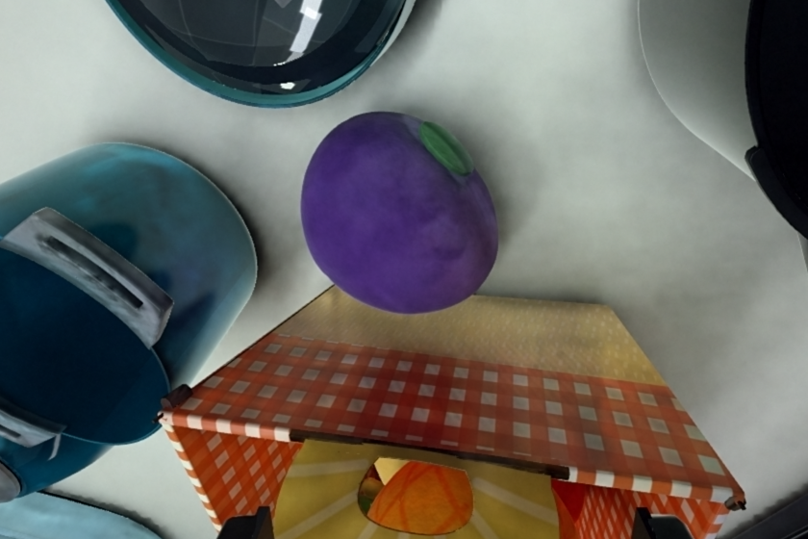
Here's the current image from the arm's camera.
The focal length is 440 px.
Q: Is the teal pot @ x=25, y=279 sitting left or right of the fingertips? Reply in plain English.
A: With the gripper as reference, the teal pot @ x=25, y=279 sits to the left.
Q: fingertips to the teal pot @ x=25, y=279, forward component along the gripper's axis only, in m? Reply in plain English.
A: The remaining forward travel before the fingers are even with the teal pot @ x=25, y=279 is 0.132 m.
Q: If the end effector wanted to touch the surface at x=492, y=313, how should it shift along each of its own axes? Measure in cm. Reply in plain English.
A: Using the gripper's own axes, the move from the fingertips to the surface at x=492, y=313 is 2.2 cm right, 2.0 cm down and 11.9 cm forward.
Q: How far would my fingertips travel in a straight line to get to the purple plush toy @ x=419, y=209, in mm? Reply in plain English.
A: Straight-line range from the fingertips to the purple plush toy @ x=419, y=209: 82 mm.
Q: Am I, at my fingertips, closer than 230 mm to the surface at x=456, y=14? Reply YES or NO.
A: YES
